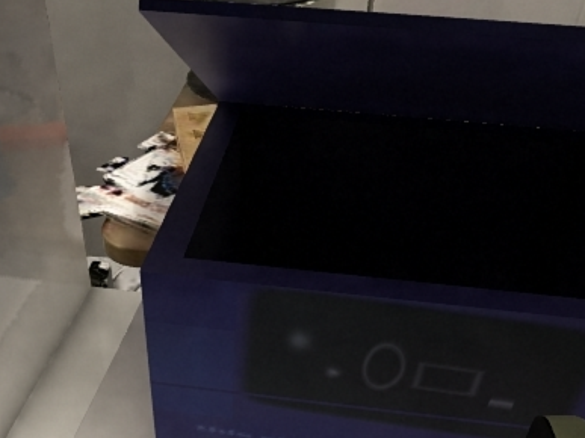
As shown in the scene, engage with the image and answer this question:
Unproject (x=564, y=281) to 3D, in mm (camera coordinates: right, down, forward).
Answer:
(124, 30, 315)

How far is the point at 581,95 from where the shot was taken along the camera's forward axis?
24.5 centimetres

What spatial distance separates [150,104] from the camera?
129.1cm

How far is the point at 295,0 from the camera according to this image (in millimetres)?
897

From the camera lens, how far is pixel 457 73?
0.23 meters

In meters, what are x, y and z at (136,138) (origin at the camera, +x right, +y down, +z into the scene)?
(-0.302, -0.151, 1.329)

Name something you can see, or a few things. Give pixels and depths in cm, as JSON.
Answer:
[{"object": "dark blue box", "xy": [328, 317], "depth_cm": 21.1}]

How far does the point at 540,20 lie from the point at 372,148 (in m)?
0.95

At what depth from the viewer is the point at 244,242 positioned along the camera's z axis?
35.3 centimetres

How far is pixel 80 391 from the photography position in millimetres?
392

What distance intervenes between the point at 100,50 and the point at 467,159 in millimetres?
1056

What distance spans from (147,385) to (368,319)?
13.8cm

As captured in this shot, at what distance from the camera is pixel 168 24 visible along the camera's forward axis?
0.662ft

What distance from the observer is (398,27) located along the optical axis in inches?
7.31
